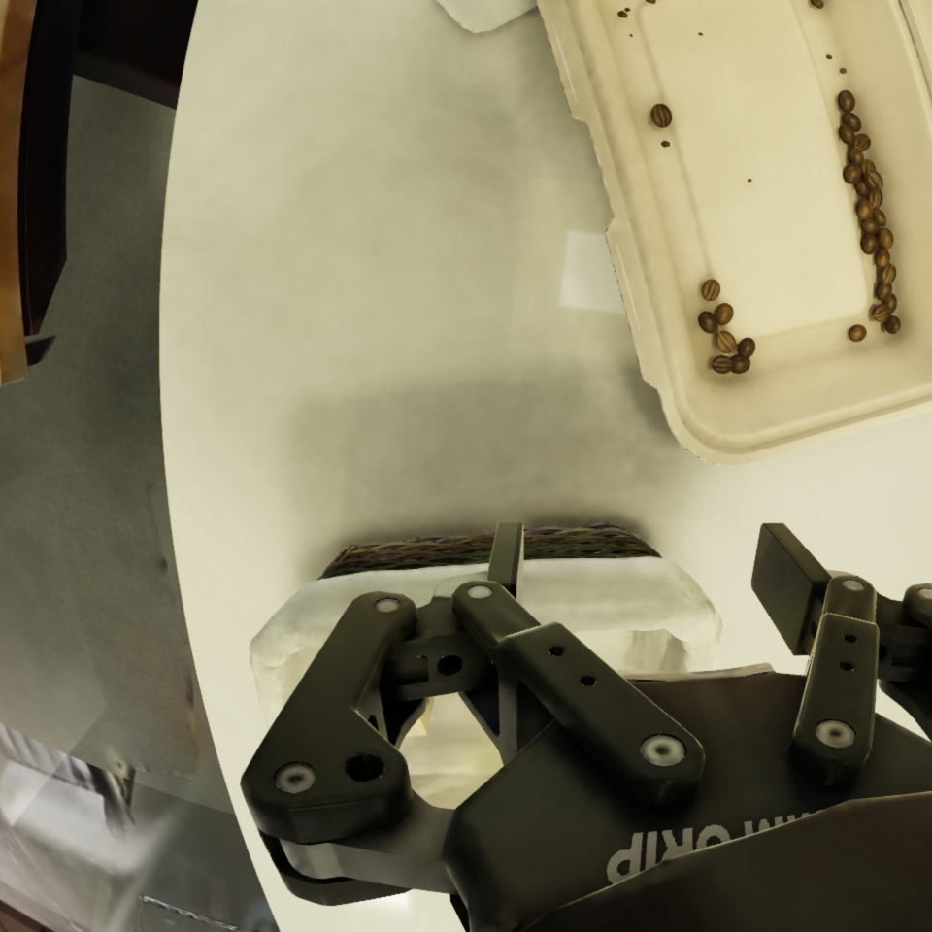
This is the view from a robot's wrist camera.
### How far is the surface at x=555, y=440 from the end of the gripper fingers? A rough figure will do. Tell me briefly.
Close to 11 cm.

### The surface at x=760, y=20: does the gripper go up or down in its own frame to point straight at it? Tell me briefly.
It's up in the gripper's frame.

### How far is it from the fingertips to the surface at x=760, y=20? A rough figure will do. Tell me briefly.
Something like 24 cm.

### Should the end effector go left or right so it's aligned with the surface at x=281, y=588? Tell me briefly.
Left, judging by the image.

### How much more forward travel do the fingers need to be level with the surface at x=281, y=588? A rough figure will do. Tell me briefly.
About 10 cm, forward only.

